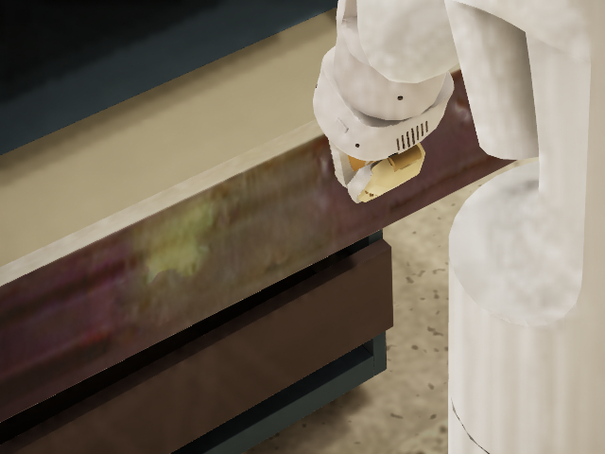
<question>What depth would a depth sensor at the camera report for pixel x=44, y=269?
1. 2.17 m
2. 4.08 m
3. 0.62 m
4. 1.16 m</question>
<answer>4. 1.16 m</answer>
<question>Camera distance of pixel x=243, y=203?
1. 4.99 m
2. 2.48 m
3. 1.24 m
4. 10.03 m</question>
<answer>3. 1.24 m</answer>
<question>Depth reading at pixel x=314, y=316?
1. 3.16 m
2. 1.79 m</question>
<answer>2. 1.79 m</answer>
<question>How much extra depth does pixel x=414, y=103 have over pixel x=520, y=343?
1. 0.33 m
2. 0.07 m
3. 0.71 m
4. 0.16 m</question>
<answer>1. 0.33 m</answer>
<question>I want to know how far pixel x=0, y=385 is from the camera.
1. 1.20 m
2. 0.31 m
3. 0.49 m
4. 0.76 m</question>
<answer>1. 1.20 m</answer>
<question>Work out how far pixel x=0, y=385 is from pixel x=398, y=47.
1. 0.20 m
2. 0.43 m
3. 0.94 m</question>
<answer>2. 0.43 m</answer>
